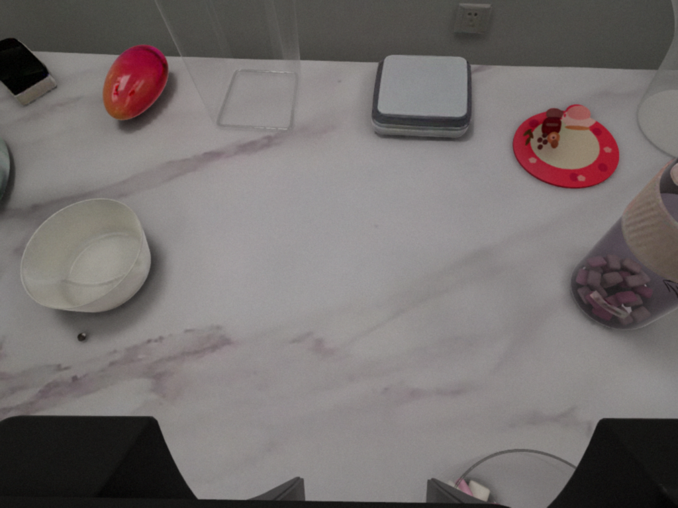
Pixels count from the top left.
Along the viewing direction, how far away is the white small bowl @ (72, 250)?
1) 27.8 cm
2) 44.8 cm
2
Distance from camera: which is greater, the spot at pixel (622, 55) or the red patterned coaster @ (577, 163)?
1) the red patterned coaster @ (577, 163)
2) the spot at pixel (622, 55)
2
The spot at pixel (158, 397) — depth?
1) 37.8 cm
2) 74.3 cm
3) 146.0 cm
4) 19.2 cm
1
